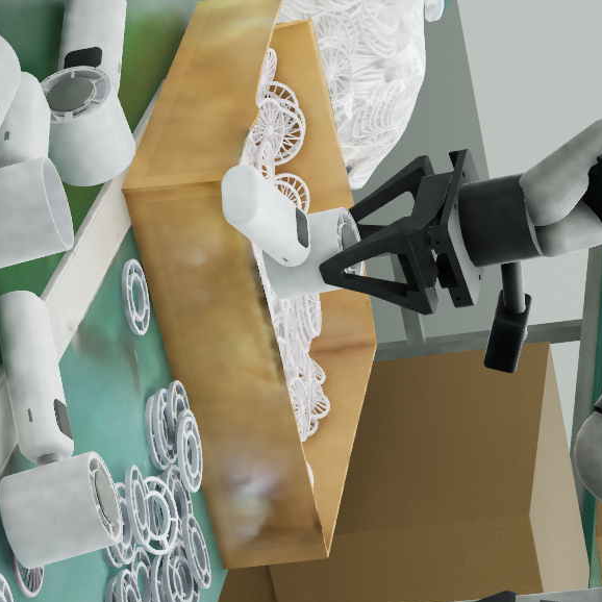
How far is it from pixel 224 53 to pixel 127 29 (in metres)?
0.112

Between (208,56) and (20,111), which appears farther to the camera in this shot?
(208,56)

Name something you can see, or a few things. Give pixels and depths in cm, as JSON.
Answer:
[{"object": "white fan", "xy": [260, 220], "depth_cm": 158.7}, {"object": "single white ring", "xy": [139, 284], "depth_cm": 172.7}]

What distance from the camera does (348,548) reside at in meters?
3.512

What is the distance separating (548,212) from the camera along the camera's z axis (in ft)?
5.325

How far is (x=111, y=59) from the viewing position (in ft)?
5.243

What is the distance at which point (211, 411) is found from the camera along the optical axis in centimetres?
180.1

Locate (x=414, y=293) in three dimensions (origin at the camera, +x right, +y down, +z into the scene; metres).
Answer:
(0.074, -0.005, 1.643)

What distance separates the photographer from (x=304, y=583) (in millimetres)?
3546

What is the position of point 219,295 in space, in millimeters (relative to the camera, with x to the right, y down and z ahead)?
(-57, -4, 1749)

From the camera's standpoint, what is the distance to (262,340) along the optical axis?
1.762 metres

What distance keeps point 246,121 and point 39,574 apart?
0.449 m

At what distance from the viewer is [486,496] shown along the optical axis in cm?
352.0

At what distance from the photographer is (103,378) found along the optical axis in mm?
1628

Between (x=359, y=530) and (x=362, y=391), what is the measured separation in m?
1.469

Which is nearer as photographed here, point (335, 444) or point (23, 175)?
point (23, 175)

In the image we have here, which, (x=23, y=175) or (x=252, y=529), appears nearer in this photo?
(x=23, y=175)

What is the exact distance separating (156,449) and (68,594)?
0.232 metres
